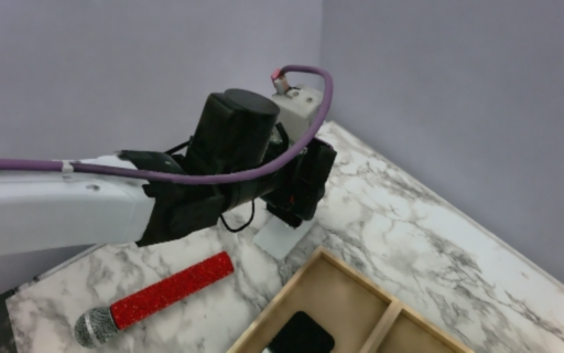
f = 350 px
**How far back from the lens is pixel (205, 340)?
1) 50.5 cm
2) 75.5 cm**
1

**How far back from the lens is the red microphone at pixel (96, 328)?
1) 12.0 cm
2) 23.8 cm
3) 47.3 cm**
3

**How far back from the lens is the phone stand at pixel (282, 237)?
1) 32.1 cm
2) 60.7 cm**
2

**How far back from the lens is pixel (490, 164)?
1) 104.0 cm
2) 193.9 cm
3) 55.8 cm
4) 361.5 cm**
3

**How far back from the lens is pixel (274, 324)?
1) 22.0 cm
2) 51.2 cm
3) 33.6 cm
4) 78.0 cm**
2

**How far back from the lens is pixel (478, 177)?
1) 58.7 cm
2) 33.1 cm
3) 104.0 cm**
1

**Guess how far pixel (116, 249) is from the lens.
1) 104.0 cm
2) 60.7 cm
3) 178.3 cm
4) 305.4 cm**
2

**How far away does pixel (411, 87) sit from the point where this was shot?
1) 237.7 cm
2) 150.7 cm
3) 95.5 cm
4) 60.6 cm**
4

